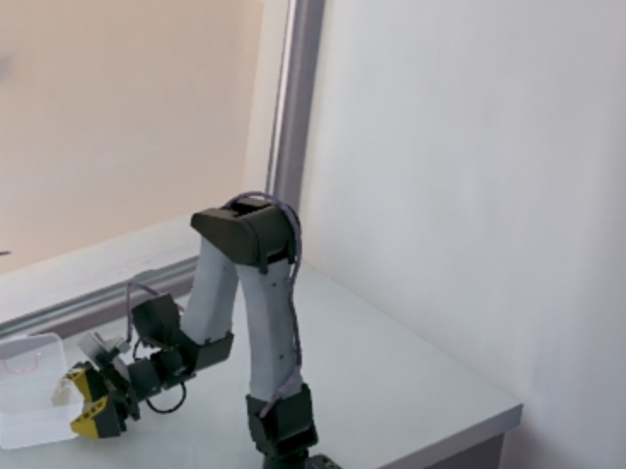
the point at [215, 266] distance from lens (metres) ... 3.51
distance from the point at [140, 328] to the point at [215, 266] (metres) ... 0.21
Euclidean the clear plastic box near [12, 370]–the point at [268, 357] (metres) ... 0.40
the clear plastic box near [12, 370] distance to camera (metres) ... 3.62
depth reading for the point at [275, 210] (metres) ... 3.45
the point at [132, 321] depth from viewpoint (metres) ... 3.60
the point at [132, 321] / the point at [164, 345] distance (metres) ... 0.06
range to the point at [120, 416] (metres) ... 3.60
